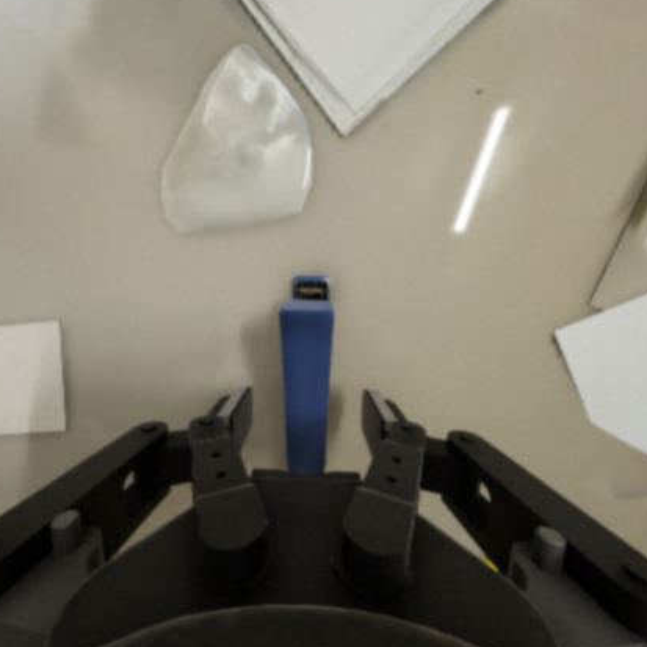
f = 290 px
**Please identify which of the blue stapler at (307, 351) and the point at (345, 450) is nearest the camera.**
The blue stapler at (307, 351).

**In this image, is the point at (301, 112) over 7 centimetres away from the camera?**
Yes.

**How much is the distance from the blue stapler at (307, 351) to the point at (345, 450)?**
9.5 centimetres.

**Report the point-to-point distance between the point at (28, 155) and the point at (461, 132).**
23.0 centimetres.

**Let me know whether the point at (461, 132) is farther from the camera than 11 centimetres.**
Yes.

